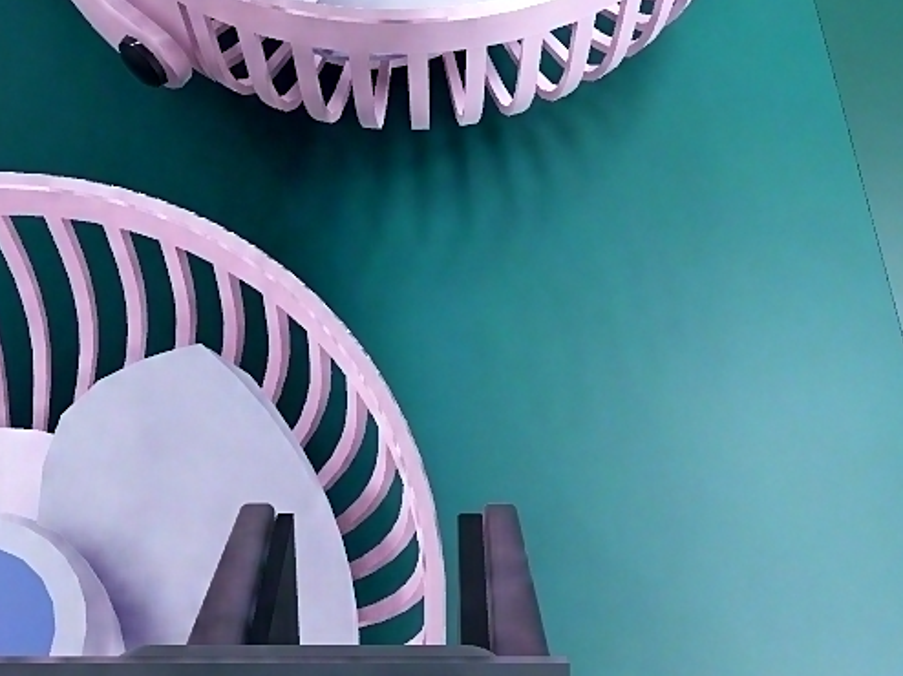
Query: if the hand moves 3 cm straight ahead, does it still fall short of the point at [306, 525]
Result: Yes.
Query: What's the remaining forward stroke to the point at [680, 539] (centimetres)?
Result: 10.7 cm.
Query: Is the point at [680, 539] left or right of the gripper, and by how much (centimetres)?
Result: 5.7 cm right.
Query: How much do the fingers need to go left or right to get in line with the point at [306, 525] (centimetres)?
Result: 1.6 cm left.
